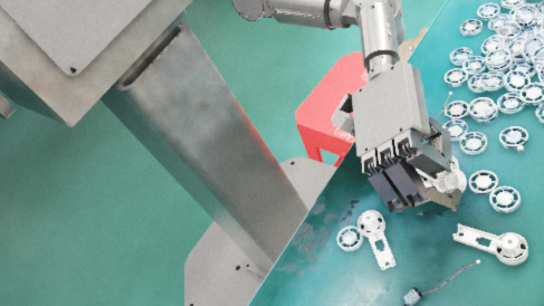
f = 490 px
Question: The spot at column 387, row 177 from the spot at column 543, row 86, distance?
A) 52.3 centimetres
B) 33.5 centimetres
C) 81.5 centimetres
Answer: B) 33.5 centimetres

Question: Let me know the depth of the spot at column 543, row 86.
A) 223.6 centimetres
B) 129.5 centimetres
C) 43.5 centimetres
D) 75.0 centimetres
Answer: D) 75.0 centimetres

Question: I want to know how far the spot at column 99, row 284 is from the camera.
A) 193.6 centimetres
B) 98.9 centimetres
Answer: A) 193.6 centimetres

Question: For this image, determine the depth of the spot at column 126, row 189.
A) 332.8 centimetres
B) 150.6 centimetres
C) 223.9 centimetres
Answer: C) 223.9 centimetres

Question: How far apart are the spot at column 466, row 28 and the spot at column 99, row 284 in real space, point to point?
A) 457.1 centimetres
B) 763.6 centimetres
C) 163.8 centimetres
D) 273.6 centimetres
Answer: C) 163.8 centimetres

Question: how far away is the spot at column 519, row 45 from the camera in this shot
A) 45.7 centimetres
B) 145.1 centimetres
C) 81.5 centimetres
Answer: C) 81.5 centimetres

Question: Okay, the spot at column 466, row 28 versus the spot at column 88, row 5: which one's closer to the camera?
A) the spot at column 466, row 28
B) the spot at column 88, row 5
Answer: B) the spot at column 88, row 5

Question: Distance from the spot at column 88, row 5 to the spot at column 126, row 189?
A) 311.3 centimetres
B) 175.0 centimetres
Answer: B) 175.0 centimetres

